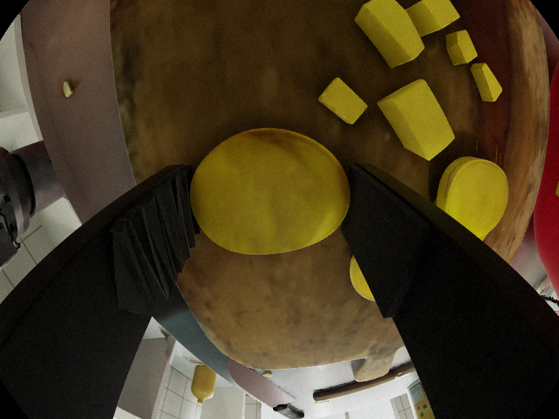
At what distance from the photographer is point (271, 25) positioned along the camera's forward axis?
6.8 centimetres

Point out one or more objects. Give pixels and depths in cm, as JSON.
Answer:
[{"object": "potato chunk", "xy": [398, 51], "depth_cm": 6.1}, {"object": "large kitchen knife", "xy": [255, 385], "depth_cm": 23.3}]

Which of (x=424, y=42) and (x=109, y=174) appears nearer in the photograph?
(x=424, y=42)

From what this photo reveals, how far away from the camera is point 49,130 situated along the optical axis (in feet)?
0.320

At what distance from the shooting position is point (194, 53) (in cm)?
7.2

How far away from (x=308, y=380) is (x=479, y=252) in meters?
0.308

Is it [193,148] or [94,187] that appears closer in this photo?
[193,148]

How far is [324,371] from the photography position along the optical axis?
229 millimetres

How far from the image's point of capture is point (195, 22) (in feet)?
0.215

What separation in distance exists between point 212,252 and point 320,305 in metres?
0.075

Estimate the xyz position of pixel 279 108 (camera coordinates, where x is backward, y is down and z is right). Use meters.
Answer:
(-0.084, -0.041, 0.000)

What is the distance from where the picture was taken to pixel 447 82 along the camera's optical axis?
0.249ft

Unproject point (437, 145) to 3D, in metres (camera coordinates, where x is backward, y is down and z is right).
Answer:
(-0.071, -0.025, 0.062)

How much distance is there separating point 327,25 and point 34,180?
34.5cm

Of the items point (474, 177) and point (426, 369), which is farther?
point (474, 177)

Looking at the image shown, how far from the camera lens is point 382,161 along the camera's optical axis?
94 mm

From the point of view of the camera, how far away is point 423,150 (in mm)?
74

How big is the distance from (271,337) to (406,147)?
15.0 cm
